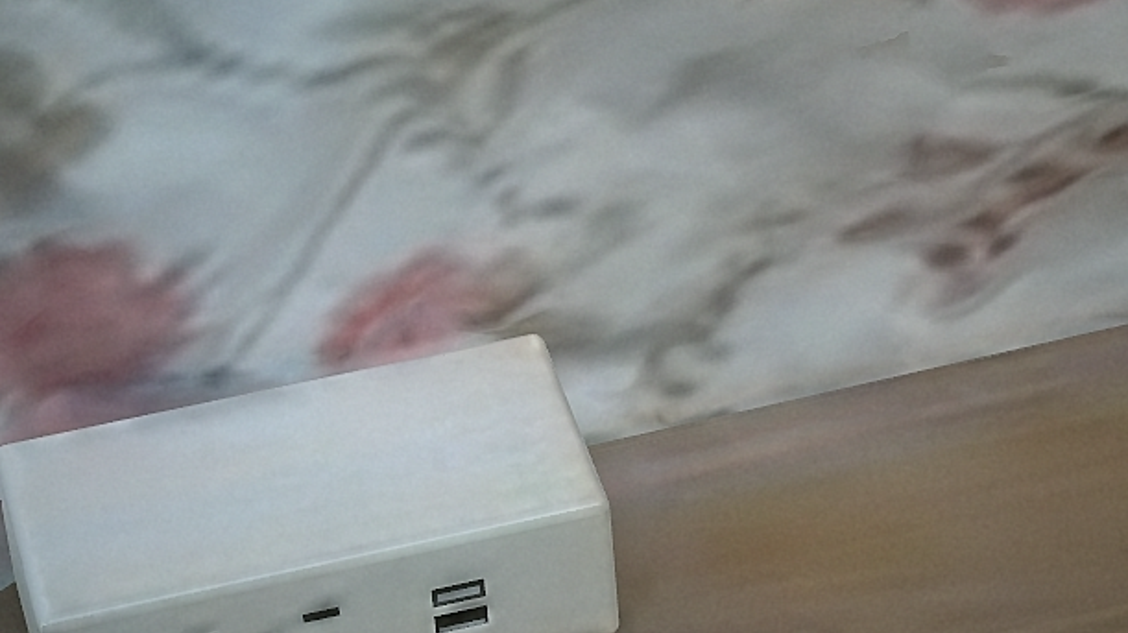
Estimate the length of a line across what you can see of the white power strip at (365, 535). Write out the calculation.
True size ~ 14.1 cm
Edge pixels: (22, 608), (601, 486)
Size in the image = sqrt((601 - 22)**2 + (608 - 486)**2) = 592 px
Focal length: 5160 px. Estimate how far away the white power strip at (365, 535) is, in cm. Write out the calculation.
Distance from the camera = focal length * true size / size in the image = 5160 * 14.1 / 592 = 122.9 cm
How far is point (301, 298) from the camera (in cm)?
126.9
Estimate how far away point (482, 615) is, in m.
1.245
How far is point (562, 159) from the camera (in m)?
1.259
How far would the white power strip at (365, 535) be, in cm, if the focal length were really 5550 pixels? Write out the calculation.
Distance from the camera = focal length * true size / size in the image = 5550 * 14.1 / 592 = 132.2 cm
